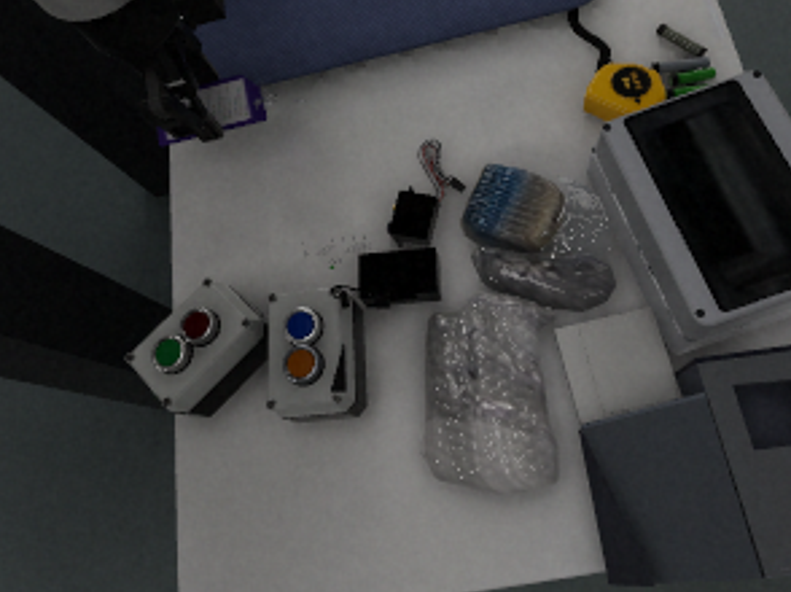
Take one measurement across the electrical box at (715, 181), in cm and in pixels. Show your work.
Physical size ≈ 19.3 cm
Edges: (676, 97), (780, 320)
Size in pixels = √((780 - 676)² + (320 - 97)²) = 246 px
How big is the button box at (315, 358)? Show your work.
Physical size ≈ 10.6 cm
Edges: (312, 290), (318, 422)
Size in pixels = √((318 - 312)² + (422 - 290)²) = 132 px
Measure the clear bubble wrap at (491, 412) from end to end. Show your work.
Physical size ≈ 16.1 cm
Edges: (491, 293), (491, 491)
Size in pixels = 491 - 293 = 198 px
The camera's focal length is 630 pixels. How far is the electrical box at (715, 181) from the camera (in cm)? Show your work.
Distance = focal length × physical size / size in pixels = 630 × 19.3 / 246 = 49.4 cm
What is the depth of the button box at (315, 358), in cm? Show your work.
Distance = focal length × physical size / size in pixels = 630 × 10.6 / 132 = 50.6 cm
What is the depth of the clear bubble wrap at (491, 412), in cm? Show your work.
Distance = focal length × physical size / size in pixels = 630 × 16.1 / 198 = 51.2 cm
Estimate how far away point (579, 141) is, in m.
0.60
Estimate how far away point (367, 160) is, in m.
0.62
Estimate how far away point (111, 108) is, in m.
1.17
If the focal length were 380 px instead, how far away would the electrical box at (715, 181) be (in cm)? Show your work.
Distance = focal length × physical size / size in pixels = 380 × 19.3 / 246 = 29.8 cm
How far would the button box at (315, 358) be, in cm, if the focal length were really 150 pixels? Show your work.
Distance = focal length × physical size / size in pixels = 150 × 10.6 / 132 = 12.0 cm
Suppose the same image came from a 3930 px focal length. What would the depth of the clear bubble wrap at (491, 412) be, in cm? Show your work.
Distance = focal length × physical size / size in pixels = 3930 × 16.1 / 198 = 319.6 cm
